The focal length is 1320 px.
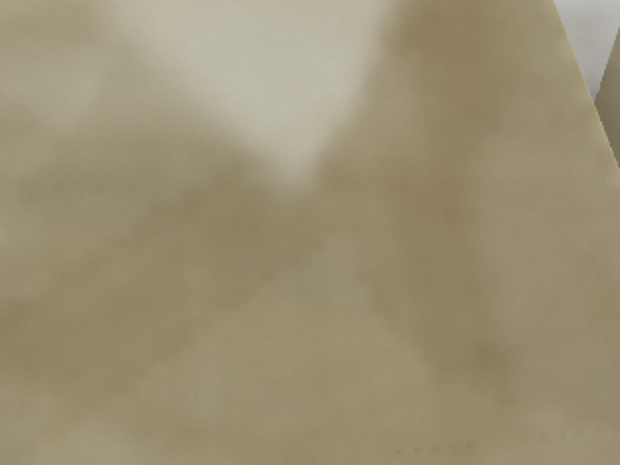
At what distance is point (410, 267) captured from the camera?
0.201m

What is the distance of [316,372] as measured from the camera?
0.618ft

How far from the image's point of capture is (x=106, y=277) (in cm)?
19.6

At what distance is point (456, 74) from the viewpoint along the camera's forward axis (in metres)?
0.228

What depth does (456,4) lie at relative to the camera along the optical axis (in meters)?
0.238

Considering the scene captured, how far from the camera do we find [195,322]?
7.56 inches

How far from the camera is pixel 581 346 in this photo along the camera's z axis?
0.637ft

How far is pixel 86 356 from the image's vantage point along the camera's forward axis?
18.7 cm

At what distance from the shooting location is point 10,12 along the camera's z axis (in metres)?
0.229
